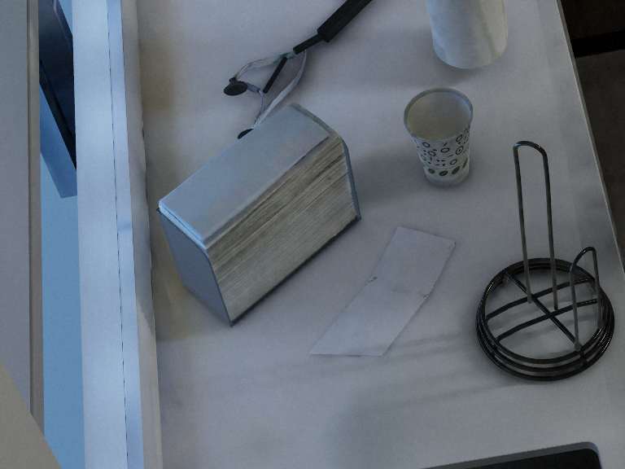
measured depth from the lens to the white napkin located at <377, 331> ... 2.27 metres
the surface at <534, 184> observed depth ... 2.37 metres
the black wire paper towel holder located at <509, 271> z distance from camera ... 2.25 metres
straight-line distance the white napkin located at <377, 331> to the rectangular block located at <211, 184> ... 0.28 metres
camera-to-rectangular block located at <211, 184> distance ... 2.21 metres
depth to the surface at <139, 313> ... 2.24 metres
